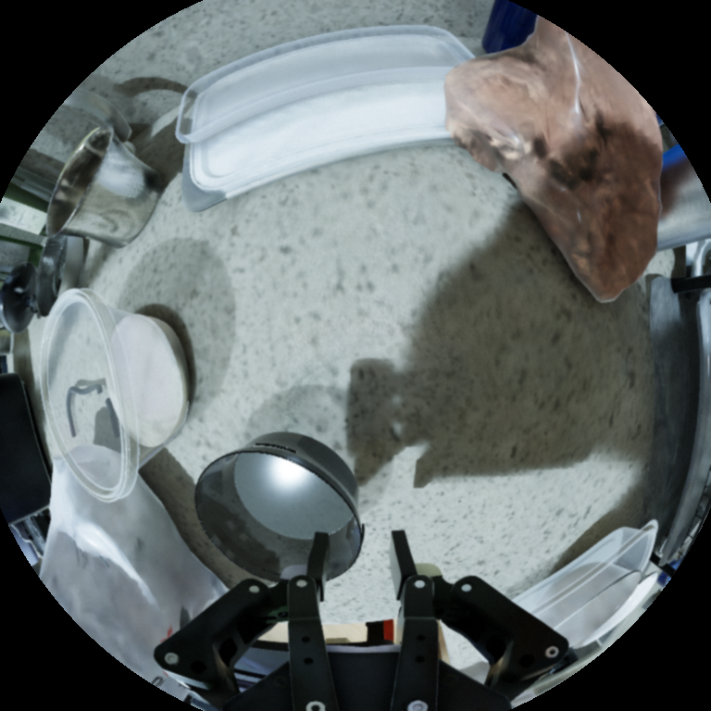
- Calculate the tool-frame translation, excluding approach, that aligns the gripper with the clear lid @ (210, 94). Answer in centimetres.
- Left 14.7 centimeters; up 36.3 centimeters
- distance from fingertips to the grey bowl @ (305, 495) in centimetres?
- 5.8 centimeters
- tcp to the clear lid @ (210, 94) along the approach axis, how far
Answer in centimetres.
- 3.4 centimeters
